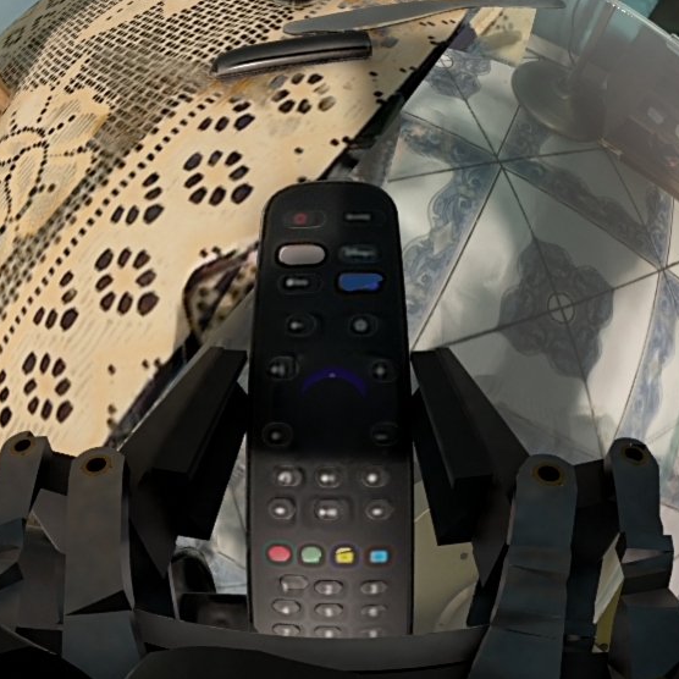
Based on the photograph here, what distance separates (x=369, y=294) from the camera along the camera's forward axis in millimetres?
119

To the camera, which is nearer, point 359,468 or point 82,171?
point 359,468

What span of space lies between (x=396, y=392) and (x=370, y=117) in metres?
0.12

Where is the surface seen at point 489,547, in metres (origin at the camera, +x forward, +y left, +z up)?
(0.064, -0.028, -0.041)

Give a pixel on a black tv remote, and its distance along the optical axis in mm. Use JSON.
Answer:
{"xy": [359, 412], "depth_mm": 112}

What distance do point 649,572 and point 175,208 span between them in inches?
6.94

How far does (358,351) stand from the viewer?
0.12m

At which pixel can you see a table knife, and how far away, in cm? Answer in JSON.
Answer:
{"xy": [396, 12], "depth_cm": 16.1}

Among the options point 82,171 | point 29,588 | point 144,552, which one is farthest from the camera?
point 82,171

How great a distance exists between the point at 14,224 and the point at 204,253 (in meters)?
0.12

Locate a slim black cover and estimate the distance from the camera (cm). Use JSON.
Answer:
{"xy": [290, 49], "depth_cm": 14.8}

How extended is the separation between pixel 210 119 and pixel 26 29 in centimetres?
27.4

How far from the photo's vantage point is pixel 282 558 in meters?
0.10

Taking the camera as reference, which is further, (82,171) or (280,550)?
(82,171)

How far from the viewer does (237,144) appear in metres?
0.15

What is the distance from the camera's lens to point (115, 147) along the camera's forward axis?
0.487 ft

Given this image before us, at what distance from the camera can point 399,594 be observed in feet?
0.33

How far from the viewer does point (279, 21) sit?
162 mm

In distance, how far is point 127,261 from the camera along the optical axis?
0.14 m

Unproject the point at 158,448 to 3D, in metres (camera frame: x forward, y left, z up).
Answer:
(0.070, 0.036, -0.023)
